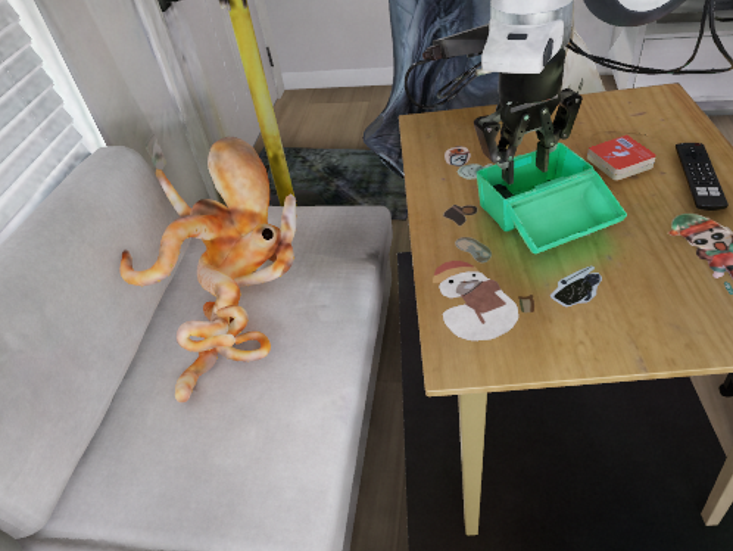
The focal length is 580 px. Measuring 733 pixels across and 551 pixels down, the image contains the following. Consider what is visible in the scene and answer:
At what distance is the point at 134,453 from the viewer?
123.7 cm

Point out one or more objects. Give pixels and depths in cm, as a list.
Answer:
- black remote control (701, 190): 80.8 cm

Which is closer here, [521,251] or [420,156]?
[521,251]

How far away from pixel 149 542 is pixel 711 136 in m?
1.22

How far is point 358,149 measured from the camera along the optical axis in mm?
2693

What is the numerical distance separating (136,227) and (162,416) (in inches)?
18.68

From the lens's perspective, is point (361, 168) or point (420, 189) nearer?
point (420, 189)

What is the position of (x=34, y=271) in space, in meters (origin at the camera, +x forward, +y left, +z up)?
(1.167, 0.669, 0.007)

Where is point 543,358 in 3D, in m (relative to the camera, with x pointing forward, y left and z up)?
(0.657, -0.201, -0.094)

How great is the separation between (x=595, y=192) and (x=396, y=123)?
1.881 ft

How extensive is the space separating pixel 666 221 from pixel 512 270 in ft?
0.74

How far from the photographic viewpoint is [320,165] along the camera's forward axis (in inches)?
103.75

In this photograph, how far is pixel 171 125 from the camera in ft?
6.78

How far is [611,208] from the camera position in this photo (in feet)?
2.55

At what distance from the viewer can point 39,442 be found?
3.658ft

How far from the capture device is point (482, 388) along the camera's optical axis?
2.102 feet

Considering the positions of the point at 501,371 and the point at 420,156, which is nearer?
the point at 501,371

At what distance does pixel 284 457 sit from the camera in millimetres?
1186
